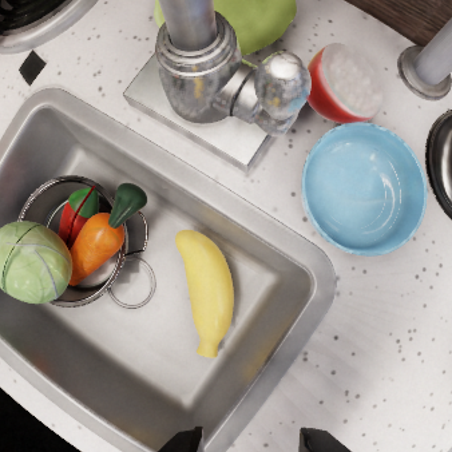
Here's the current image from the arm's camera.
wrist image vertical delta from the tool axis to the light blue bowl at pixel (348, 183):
13.6 cm up.
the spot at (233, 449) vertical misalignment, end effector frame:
4.0 cm down.
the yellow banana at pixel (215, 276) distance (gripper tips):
12.2 cm.
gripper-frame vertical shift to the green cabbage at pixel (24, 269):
8.2 cm up.
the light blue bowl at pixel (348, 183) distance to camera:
20.5 cm.
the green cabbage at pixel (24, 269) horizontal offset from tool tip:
14.6 cm left.
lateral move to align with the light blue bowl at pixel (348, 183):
6.1 cm right.
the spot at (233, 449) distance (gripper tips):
7.1 cm.
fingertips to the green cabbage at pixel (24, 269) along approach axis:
4.6 cm.
